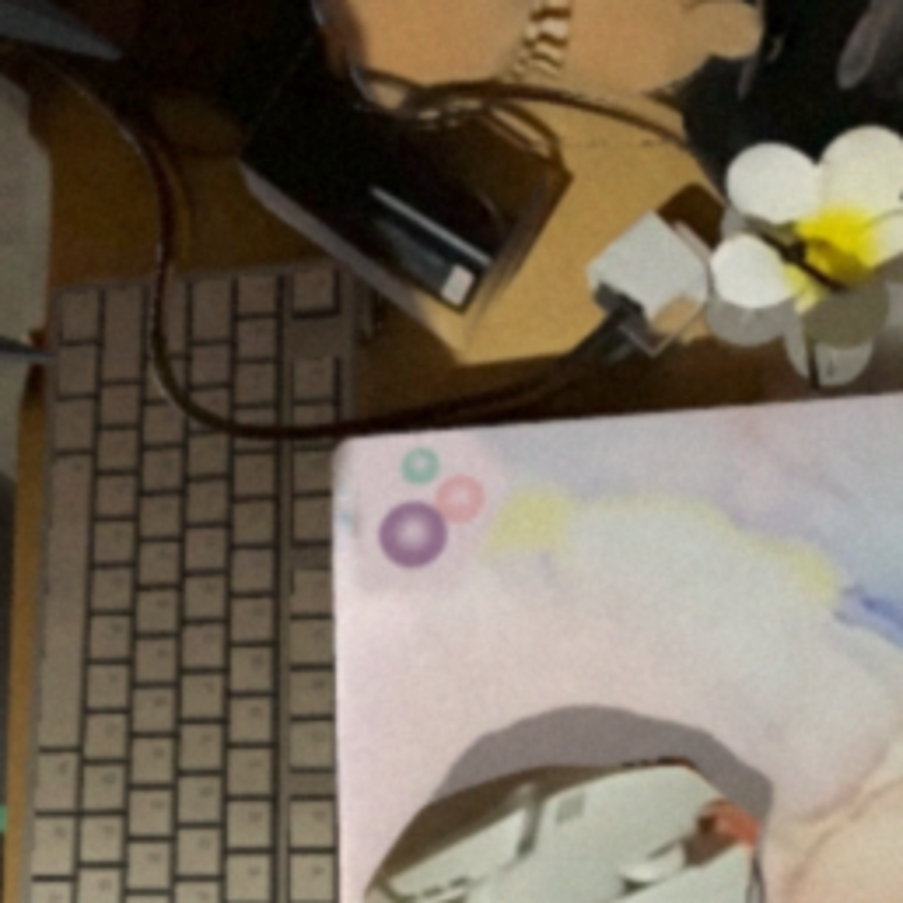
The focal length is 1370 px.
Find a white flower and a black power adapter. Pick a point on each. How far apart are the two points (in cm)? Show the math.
White flower: pixel (806, 239), depth ≈ 50.9 cm
Black power adapter: pixel (470, 222), depth ≈ 53.4 cm
Offset in the image plane ≈ 12.3 cm
Depth offset = 53.4 − 50.9 = 2.5 cm
Straight-line distance = √(offset in the image plane² + depth offset²) = √(12.3² + 2.5²) = 12.6 cm
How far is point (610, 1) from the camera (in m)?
0.50
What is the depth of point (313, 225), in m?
0.56
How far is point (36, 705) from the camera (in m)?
0.54
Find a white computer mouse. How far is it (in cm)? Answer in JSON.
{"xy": [516, 894], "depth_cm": 41.8}
